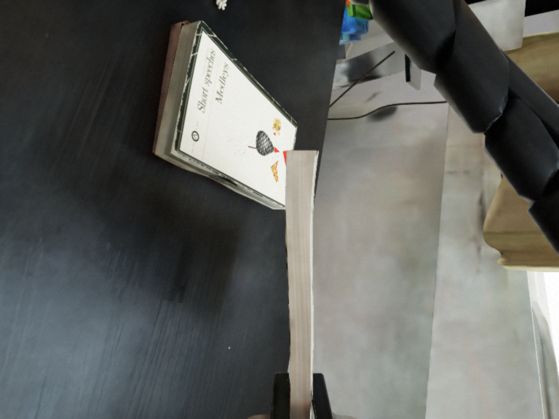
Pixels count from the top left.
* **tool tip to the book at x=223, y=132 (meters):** 0.201
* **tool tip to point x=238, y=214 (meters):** 0.219
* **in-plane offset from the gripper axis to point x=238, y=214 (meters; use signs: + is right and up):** (-0.051, 0.061)
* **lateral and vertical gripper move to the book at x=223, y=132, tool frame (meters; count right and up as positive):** (-0.055, 0.137)
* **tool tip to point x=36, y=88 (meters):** 0.209
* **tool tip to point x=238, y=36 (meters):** 0.329
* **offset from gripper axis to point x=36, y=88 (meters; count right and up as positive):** (-0.141, 0.149)
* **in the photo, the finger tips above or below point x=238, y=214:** below
